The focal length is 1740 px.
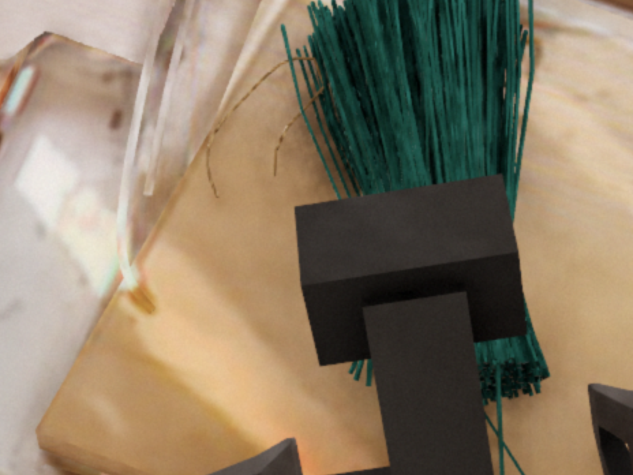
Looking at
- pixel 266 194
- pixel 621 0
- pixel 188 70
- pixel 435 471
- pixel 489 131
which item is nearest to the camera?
pixel 621 0

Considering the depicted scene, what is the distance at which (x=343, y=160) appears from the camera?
1.729ft

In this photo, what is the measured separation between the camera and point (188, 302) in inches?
20.38

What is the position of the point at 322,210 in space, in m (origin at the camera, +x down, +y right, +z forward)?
(-0.005, 0.001, 0.346)

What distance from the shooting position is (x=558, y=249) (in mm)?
534

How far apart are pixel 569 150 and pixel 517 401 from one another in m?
0.086

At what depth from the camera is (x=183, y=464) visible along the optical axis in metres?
0.497

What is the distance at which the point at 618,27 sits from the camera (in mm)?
569

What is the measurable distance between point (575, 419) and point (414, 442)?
0.179 metres

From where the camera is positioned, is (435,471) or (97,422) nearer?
(435,471)

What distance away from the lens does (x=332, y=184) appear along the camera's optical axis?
519 mm

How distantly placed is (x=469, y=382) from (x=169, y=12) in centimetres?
26.2

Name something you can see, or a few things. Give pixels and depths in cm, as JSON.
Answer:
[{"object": "thin translucent strip", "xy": [158, 15], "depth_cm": 55.4}]

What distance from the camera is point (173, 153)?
55.8 cm

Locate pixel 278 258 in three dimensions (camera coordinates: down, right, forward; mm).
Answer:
(6, -11, 526)

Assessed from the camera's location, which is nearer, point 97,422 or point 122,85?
point 97,422

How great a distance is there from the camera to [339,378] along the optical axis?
1.677 feet

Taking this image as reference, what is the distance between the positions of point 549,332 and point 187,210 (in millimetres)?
115
